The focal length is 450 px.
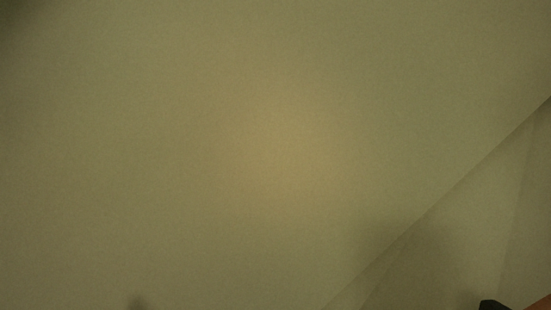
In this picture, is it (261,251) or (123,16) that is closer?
(261,251)

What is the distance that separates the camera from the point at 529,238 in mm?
151

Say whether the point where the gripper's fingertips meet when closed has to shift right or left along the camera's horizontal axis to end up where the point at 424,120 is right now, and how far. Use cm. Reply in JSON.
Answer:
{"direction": "right", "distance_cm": 5.4}

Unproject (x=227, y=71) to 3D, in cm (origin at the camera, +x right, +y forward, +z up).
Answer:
(-1.7, 16.3, 3.0)

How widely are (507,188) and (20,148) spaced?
168mm

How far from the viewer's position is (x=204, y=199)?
0.497ft

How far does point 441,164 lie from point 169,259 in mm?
96

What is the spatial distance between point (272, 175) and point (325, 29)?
0.058 m

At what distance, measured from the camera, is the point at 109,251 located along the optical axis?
5.80 inches

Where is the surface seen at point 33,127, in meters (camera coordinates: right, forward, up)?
(-0.085, 0.159, 0.009)

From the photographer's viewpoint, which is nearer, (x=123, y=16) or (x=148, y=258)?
(x=148, y=258)

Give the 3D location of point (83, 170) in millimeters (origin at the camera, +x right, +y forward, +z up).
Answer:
(-65, 155, -5)

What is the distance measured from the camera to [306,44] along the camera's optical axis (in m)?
0.166

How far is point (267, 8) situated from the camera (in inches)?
6.68

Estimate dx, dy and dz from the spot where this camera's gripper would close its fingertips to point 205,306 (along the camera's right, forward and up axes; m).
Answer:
(-0.020, 0.037, -0.008)

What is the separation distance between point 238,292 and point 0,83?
4.44 inches

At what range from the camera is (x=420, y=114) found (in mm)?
159

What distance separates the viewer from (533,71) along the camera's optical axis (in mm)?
163

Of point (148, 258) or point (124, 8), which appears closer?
point (148, 258)

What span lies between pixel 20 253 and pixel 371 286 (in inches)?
4.51

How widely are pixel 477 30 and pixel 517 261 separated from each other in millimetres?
83

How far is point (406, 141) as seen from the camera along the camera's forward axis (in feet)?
0.513

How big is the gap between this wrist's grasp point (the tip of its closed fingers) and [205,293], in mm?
43

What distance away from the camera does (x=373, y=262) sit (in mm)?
148
